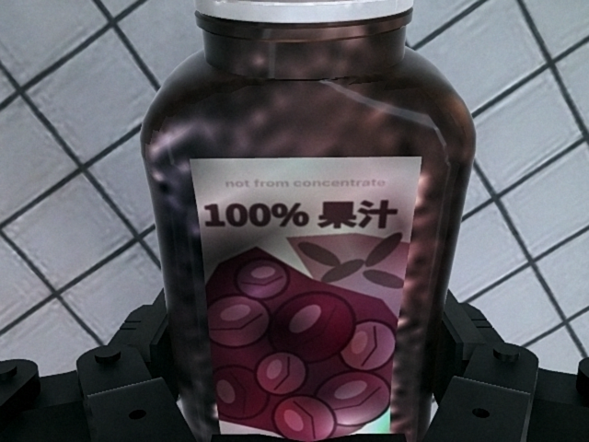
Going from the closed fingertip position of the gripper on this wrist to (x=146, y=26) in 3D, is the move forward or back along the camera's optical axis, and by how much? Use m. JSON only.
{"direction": "forward", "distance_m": 0.068}

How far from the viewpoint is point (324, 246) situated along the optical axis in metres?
0.108

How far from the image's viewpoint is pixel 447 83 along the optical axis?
0.101 m

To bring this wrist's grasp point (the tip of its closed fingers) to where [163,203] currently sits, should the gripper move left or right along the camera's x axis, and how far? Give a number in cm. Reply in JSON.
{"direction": "left", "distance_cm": 2.8}

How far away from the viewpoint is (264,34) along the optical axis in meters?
0.089

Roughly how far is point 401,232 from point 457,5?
0.158 meters

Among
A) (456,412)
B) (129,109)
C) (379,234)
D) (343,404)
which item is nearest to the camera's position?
(456,412)

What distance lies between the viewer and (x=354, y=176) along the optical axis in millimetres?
99

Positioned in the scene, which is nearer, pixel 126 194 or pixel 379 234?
pixel 379 234

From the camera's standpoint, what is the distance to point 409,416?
132 mm

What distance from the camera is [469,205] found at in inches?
9.86

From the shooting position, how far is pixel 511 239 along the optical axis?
0.258 meters

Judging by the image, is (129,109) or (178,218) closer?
(178,218)

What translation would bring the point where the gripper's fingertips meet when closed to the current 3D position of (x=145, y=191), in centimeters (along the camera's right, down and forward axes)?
(-6.8, -4.0, 8.9)

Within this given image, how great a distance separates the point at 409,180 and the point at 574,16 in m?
0.180

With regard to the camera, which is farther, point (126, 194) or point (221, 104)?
point (126, 194)

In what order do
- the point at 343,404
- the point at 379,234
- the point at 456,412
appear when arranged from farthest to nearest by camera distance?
the point at 343,404 > the point at 379,234 > the point at 456,412

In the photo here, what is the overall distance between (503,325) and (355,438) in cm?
20.6

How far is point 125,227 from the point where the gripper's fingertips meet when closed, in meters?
0.123

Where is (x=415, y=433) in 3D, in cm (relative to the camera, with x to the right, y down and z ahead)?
(3.0, 5.2, 13.5)

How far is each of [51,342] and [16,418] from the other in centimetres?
17.3

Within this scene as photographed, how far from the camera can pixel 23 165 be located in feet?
0.775

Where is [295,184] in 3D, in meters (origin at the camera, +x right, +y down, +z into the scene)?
(0.000, -0.007, 0.101)

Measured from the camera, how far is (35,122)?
23.1 centimetres

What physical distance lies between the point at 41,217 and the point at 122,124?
0.182 feet

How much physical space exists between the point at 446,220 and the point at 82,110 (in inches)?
7.02

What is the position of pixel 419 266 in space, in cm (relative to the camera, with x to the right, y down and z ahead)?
(2.5, 0.9, 11.0)
